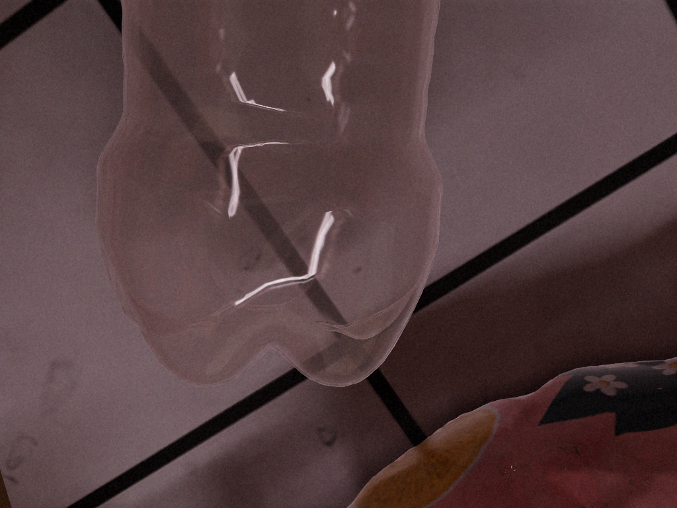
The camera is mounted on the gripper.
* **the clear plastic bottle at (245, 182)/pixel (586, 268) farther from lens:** pixel (586, 268)
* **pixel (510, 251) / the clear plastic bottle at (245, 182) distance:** 86 millimetres
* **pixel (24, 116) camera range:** 178 millimetres
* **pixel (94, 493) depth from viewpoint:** 205 millimetres
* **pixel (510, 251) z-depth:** 187 millimetres
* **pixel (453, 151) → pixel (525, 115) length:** 17 millimetres
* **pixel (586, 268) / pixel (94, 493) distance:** 133 millimetres
